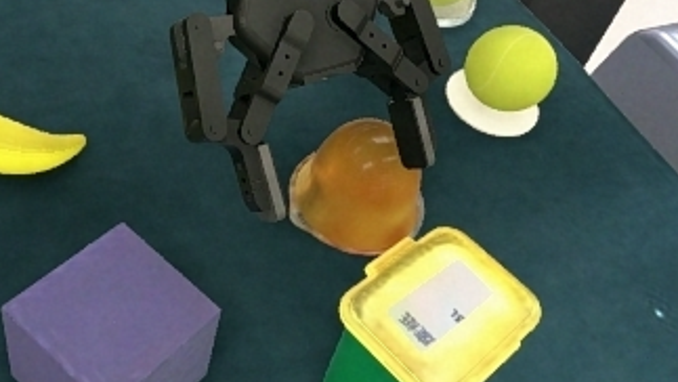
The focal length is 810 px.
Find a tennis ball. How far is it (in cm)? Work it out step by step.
Pixel: (504, 64)
Edge pixels: (478, 100), (543, 35)
Apparent size = √((543 − 478)² + (100 − 35)²) = 92 px
True size ≈ 6.3 cm
Distance = focal length × true size ÷ apparent size = 810 × 6.3 ÷ 92 = 55.5 cm
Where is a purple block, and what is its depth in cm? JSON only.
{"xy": [95, 380], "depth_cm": 34.8}
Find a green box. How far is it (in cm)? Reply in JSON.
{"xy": [416, 317], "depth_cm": 38.3}
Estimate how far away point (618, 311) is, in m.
0.511
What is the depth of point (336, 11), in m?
0.397
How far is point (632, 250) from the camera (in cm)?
54.7
